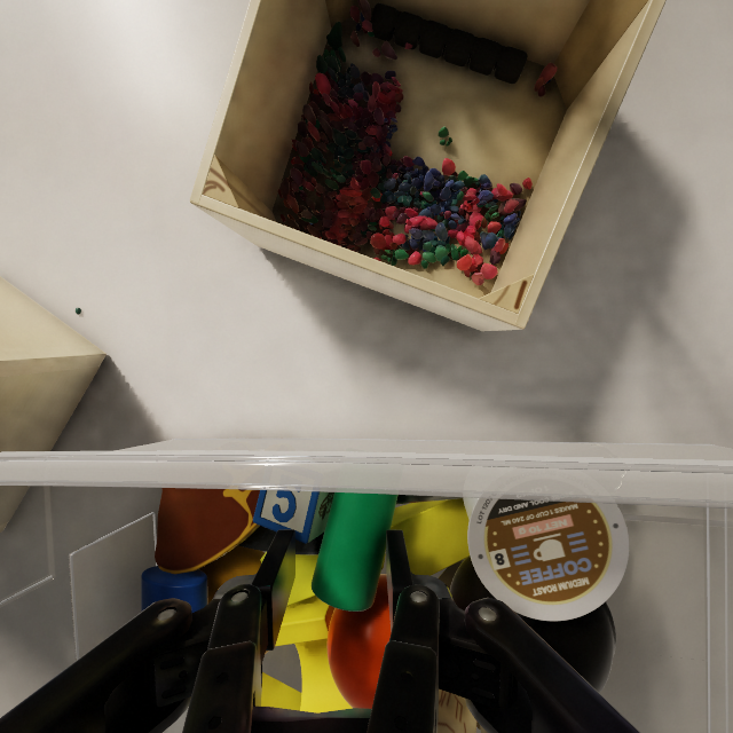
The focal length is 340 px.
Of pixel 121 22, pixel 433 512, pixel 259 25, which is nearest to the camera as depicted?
pixel 259 25

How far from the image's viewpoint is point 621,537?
0.357 ft

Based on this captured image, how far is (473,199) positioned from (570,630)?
182 millimetres

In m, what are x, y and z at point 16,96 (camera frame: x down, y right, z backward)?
(-0.154, -0.199, -0.194)

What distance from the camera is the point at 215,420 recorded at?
0.200 metres

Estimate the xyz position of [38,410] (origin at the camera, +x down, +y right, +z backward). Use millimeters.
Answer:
(24, -176, -183)

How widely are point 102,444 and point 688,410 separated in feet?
1.084

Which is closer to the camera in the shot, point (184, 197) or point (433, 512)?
point (433, 512)

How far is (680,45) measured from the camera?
162mm

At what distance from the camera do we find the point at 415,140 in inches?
6.78

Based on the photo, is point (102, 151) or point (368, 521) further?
point (102, 151)

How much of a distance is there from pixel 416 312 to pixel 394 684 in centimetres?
15.0

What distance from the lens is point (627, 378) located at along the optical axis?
0.582ft

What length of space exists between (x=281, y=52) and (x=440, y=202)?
0.302 ft

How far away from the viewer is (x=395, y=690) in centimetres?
6.9

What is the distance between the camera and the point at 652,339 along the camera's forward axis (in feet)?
0.572

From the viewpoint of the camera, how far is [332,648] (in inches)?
5.81
